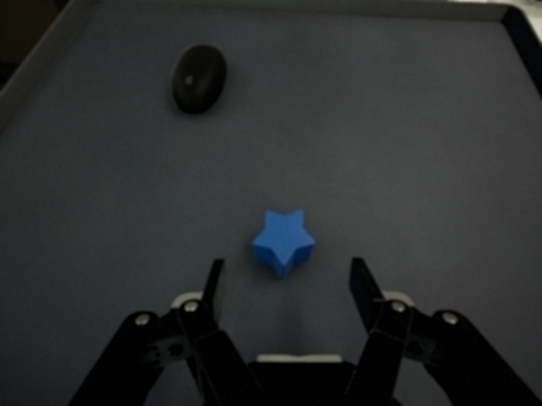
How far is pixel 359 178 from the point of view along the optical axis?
0.272m

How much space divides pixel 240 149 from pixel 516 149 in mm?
276

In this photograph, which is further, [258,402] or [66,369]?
[66,369]

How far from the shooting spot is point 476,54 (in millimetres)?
360

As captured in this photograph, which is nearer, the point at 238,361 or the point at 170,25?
the point at 238,361

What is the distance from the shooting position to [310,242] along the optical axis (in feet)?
0.646

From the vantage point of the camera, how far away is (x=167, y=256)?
23.6cm

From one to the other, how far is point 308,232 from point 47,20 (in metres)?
1.739

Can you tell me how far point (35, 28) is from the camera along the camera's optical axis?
1.357 meters

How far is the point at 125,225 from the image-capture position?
9.82 inches

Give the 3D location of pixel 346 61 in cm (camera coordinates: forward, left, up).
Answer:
(35.4, -9.4, 17.5)

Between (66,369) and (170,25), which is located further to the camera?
(170,25)

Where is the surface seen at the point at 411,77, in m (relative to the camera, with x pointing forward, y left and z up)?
(0.340, -0.166, 0.149)

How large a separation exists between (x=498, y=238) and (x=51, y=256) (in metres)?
0.373

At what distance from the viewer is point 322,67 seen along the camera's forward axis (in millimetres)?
350

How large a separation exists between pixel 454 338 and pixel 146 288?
203 mm

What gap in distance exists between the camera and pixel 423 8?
39.0cm
